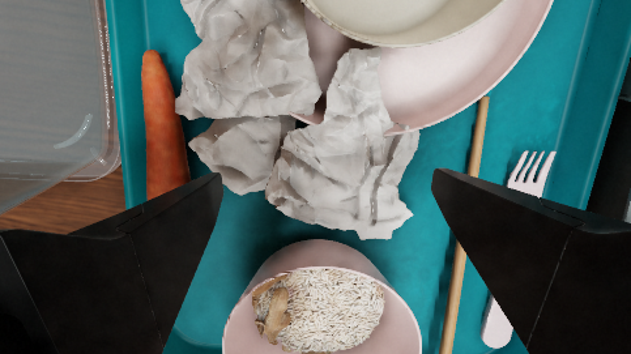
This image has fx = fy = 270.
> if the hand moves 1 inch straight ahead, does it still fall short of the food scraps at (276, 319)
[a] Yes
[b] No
a
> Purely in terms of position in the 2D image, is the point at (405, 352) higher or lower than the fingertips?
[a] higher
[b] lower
b
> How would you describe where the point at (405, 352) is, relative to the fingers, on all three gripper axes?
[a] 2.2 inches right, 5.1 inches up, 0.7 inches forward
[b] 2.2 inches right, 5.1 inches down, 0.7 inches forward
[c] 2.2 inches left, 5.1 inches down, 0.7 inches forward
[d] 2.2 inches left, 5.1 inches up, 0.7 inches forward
b
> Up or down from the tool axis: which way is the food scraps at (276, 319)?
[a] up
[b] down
b
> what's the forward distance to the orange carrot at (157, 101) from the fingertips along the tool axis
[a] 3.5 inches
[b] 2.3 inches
b
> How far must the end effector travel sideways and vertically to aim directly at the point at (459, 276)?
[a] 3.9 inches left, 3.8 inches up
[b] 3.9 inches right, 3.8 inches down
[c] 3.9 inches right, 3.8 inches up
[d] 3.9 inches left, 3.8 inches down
b
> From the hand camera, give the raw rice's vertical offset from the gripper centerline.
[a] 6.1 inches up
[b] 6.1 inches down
b
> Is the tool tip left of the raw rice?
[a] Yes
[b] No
b
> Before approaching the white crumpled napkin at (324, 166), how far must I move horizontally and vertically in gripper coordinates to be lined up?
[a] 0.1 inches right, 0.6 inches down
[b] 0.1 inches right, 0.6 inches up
a
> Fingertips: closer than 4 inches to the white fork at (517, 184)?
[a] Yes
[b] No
b
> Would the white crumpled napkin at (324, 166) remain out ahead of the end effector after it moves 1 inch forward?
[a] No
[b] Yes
b
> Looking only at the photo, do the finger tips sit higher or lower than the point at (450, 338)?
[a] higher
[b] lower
a
